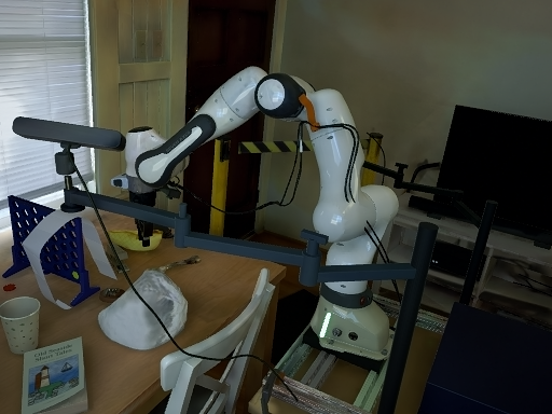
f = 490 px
The paper cup at [17, 312] appears at a camera distance of 1.17m.
The camera sees the white paper strip at [93, 239] at a depth of 1.39m.
Of the surface at [275, 78] and the surface at [421, 71], the one in front from the camera's view is the surface at [275, 78].
The estimated depth of the surface at [446, 247] from the camera is 2.71m.
